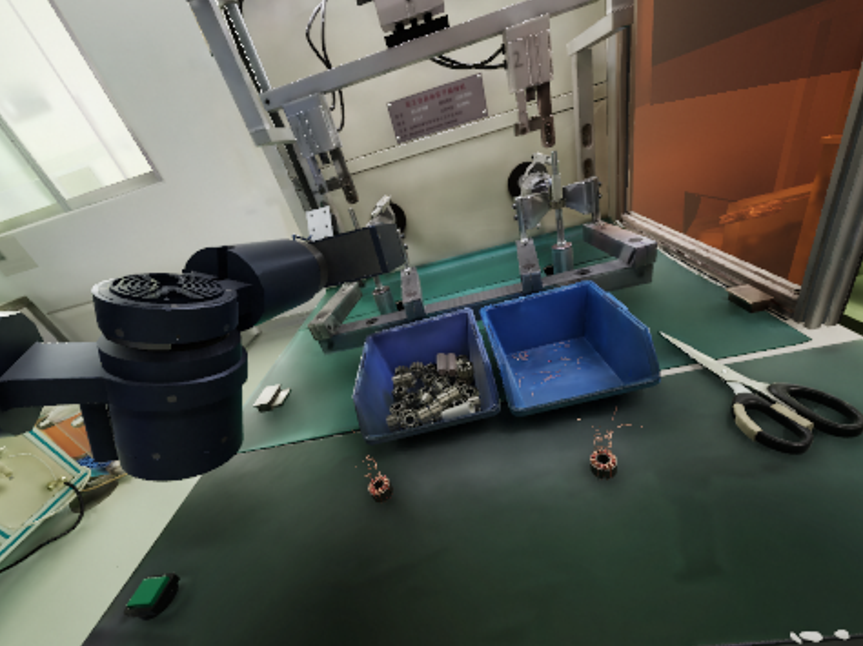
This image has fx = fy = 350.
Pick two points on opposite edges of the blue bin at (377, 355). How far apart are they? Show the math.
True span ≈ 12.3 cm
Opposite edges: (353, 393), (489, 359)
Span in the image = √((489 − 353)² + (393 − 359)²) = 140 px
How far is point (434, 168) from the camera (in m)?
0.65
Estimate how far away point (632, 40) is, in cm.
52.4
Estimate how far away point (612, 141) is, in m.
0.62
